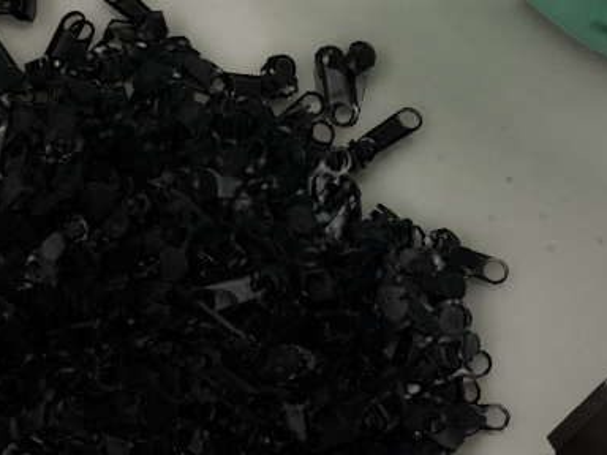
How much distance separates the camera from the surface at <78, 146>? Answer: 86.0 cm.
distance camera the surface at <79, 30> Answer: 89.0 cm.
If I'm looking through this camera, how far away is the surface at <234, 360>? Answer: 81.9 cm.
